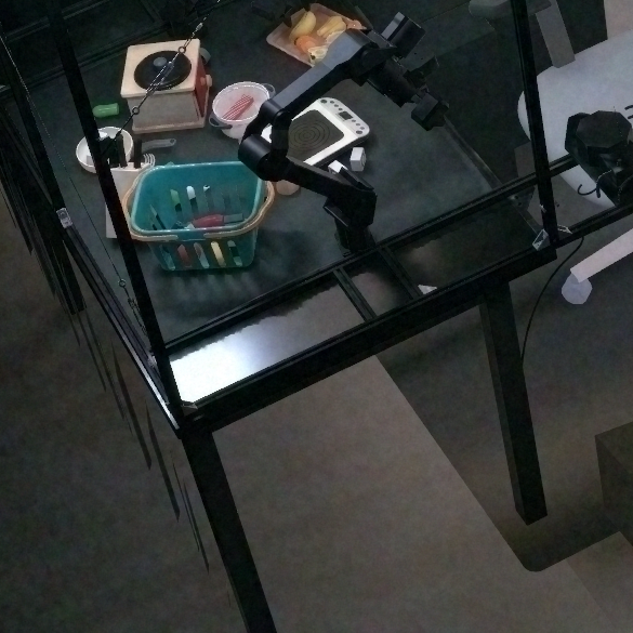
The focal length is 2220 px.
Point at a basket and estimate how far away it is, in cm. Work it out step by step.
Pixel: (155, 183)
Edge pixels: (196, 163), (201, 269)
Size in pixels = sqrt((201 - 196)^2 + (269 - 163)^2) = 106 px
Physical size ≈ 19.9 cm
Distance = focal length * physical size / size in pixels = 2220 * 19.9 / 106 = 416.8 cm
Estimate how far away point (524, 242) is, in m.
4.07
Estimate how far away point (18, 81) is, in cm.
403.3
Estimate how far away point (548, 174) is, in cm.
391.3
